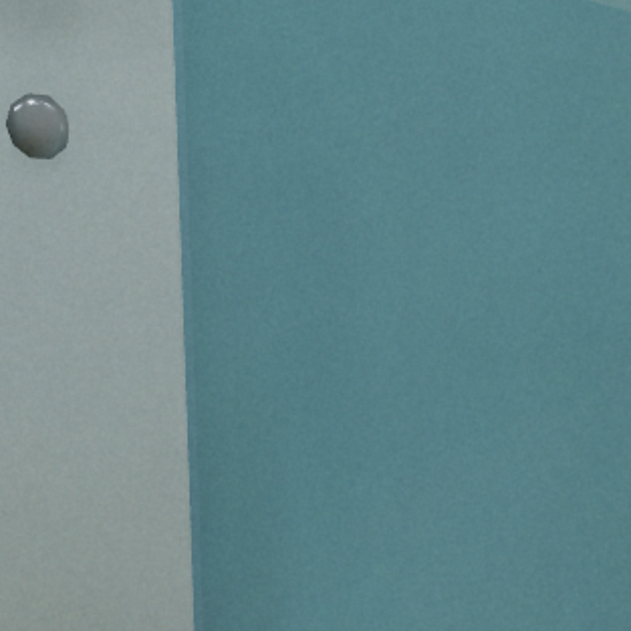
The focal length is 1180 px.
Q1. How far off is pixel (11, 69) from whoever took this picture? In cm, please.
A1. About 9.8 cm.

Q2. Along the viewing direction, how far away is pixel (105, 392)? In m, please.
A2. Its depth is about 0.104 m.

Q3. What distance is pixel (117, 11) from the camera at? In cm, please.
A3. It's about 10.5 cm away.

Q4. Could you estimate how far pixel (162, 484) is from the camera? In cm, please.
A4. 10.8 cm, roughly.

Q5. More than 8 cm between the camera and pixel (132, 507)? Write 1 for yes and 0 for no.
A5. 1

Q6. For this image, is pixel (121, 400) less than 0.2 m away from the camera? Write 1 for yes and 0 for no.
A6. 1

